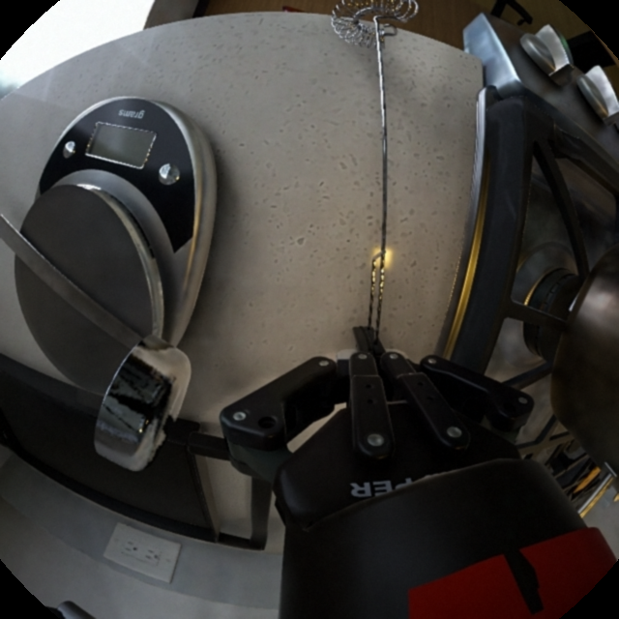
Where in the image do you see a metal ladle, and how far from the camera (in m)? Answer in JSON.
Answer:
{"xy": [134, 433], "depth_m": 0.080}

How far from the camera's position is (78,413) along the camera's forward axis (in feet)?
0.629

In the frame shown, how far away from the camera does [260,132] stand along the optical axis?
0.136 meters

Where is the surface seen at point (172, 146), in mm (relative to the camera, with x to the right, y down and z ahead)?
(-74, -89, 118)

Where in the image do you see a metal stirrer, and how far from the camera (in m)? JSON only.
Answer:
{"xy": [377, 29], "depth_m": 0.088}

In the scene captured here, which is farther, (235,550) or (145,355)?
(235,550)

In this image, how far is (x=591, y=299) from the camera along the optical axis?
10.2 cm

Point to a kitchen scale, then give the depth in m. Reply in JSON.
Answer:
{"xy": [130, 163], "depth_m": 0.118}

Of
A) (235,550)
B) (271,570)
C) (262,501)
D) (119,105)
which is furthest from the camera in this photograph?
(235,550)

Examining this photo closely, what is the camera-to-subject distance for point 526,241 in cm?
18.9

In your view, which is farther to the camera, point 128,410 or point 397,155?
point 397,155

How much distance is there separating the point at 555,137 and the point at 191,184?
22.0 cm

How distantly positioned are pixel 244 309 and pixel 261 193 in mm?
73

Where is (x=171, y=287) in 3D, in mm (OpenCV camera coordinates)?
(-79, -12, 143)

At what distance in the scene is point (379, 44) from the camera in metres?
0.092

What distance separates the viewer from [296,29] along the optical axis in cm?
11.0

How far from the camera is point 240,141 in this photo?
0.138 meters

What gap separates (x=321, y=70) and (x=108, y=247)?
0.160m

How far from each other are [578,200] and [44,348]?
0.507 meters

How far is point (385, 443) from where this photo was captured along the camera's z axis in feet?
0.226
